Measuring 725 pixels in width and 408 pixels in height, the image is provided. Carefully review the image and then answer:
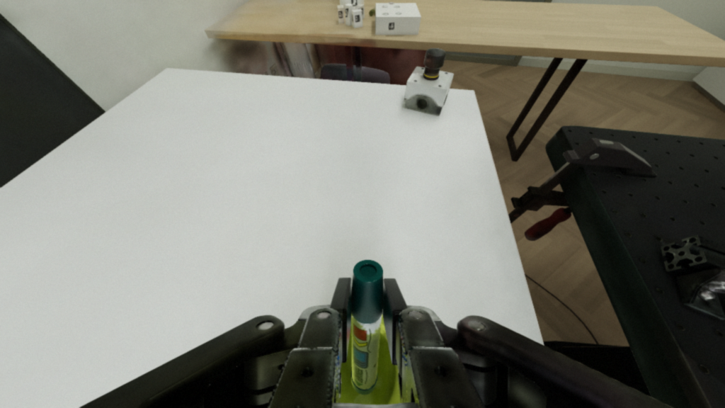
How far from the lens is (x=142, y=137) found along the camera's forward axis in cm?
41.7

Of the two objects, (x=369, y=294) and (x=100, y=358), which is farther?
(x=100, y=358)

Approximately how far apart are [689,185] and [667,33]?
1.089m

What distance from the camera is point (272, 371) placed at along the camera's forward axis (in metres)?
0.065

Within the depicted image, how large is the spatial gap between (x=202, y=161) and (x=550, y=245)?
1415 mm

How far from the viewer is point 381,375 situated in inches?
8.21

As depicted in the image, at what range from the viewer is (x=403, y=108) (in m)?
0.472

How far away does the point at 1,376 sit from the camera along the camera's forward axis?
214mm

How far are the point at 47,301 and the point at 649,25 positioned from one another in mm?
1816

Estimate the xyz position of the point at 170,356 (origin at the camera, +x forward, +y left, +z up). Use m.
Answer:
(0.223, 0.198, -0.158)

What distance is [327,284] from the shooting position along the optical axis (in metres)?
0.263

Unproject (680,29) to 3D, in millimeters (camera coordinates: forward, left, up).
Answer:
(829, -1226, 672)

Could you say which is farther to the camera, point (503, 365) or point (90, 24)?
point (90, 24)

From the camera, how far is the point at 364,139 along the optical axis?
414mm

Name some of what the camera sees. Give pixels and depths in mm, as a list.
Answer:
- marker [362,372]: 139 mm
- stop button [420,88]: 426 mm
- white box [403,18]: 780 mm

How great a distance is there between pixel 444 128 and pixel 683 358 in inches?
15.36

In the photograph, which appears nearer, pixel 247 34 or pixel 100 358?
pixel 100 358

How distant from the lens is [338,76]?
163.4 centimetres
